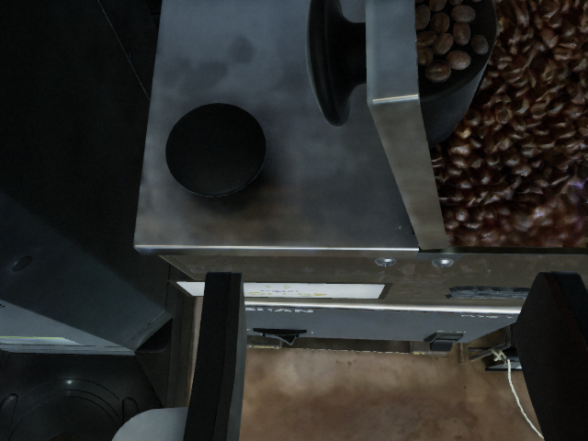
Answer this for the image: the surface at 9,432 closer to the camera than the surface at 550,5? Write 1 for yes and 0 for no.
0
Could you work out the distance between the surface at 379,93 and the surface at 201,62? I need it in m. Roughly is fine.
0.15 m.
Relative to the surface at 379,93, how far back does the surface at 257,111 sit? I need it in m. Roughly is fine.
0.12 m.
what is distance of the surface at 54,57 to the camera
I need it in m. Roughly is fine.
0.32 m.
Straight-line distance, the surface at 469,62 to the surface at 257,111? I need it in m. Roughly is fine.
0.10 m.
Where along the depth axis is the surface at 201,62, counting from the camera? I need it in m. Roughly is fine.
0.24 m.
Depth of the surface at 469,62 from the viewer? I need it in m. Roughly is fine.
0.25 m.
